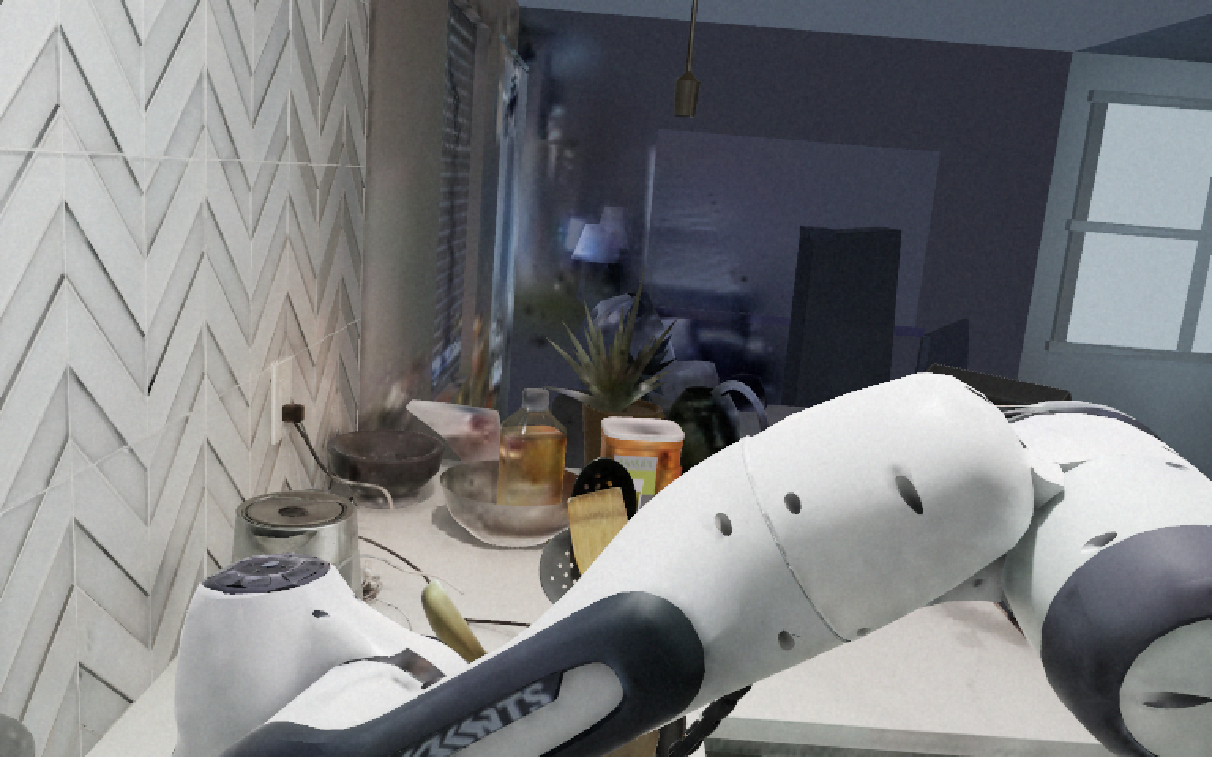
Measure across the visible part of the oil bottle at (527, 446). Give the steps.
True size: about 10.8 cm
Edge pixels: (500, 445), (564, 449)
Size in pixels = sqrt((564 - 500)^2 + (449 - 445)^2) = 64 px
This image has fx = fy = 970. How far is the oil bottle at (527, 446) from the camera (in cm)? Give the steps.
Distance = focal length * true size / size in pixels = 970 * 10.8 / 64 = 163.7 cm
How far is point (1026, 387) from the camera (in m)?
1.108
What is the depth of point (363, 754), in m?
0.425
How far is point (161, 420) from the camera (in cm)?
108.7
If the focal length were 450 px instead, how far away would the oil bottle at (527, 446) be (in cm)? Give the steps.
Distance = focal length * true size / size in pixels = 450 * 10.8 / 64 = 75.9 cm
